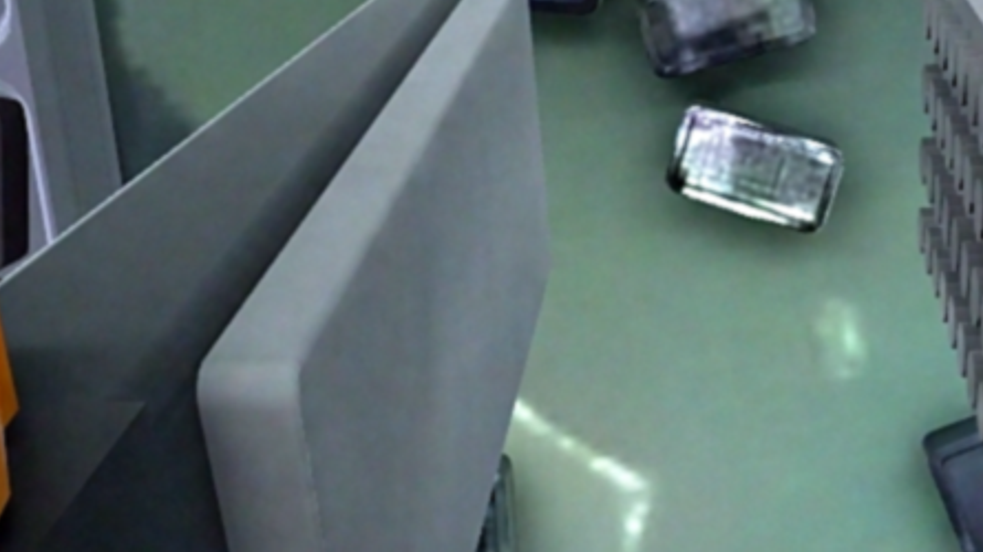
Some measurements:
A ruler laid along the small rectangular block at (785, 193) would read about 1.1 inches.
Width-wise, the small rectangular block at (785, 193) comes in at 0.6 inches.
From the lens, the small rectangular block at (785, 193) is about 10.0 inches away.
